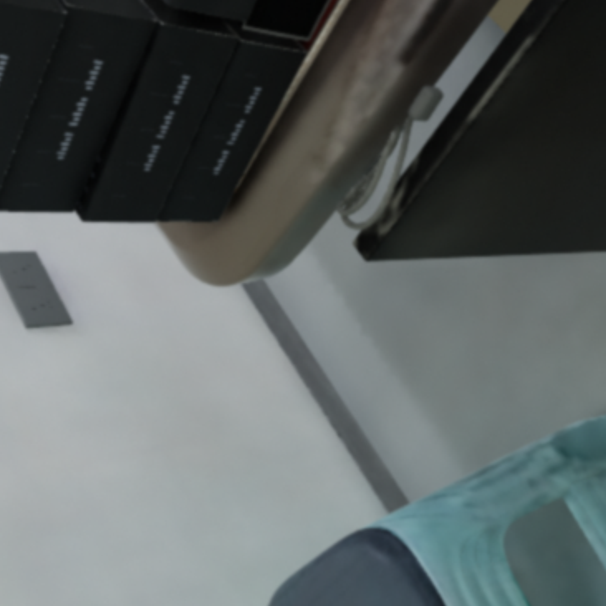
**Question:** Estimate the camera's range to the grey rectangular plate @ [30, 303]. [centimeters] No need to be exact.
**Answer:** The camera is separated from the grey rectangular plate @ [30, 303] by 157 centimetres.

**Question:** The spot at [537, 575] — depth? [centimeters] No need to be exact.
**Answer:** The camera is separated from the spot at [537, 575] by 155 centimetres.

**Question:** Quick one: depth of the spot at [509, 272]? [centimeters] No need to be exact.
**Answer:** The image puts the spot at [509, 272] at a depth of 157 centimetres.

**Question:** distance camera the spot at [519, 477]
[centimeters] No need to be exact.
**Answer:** The camera sees the spot at [519, 477] at a depth of 123 centimetres.

